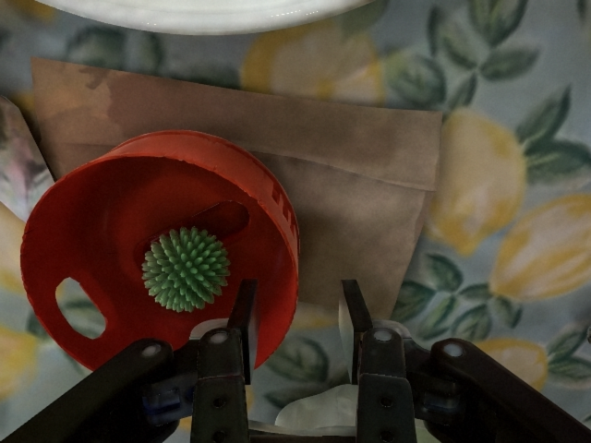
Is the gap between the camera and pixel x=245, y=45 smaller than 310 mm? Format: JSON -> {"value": true}
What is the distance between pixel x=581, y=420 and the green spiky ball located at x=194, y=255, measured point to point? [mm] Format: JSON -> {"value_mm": 313}
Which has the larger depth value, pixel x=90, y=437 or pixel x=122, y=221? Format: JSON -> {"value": "pixel x=122, y=221"}
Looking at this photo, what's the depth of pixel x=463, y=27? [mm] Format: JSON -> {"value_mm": 202}
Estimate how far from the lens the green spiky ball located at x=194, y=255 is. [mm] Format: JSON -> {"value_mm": 186}
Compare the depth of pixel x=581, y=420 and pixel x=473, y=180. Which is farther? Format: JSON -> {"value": "pixel x=581, y=420"}
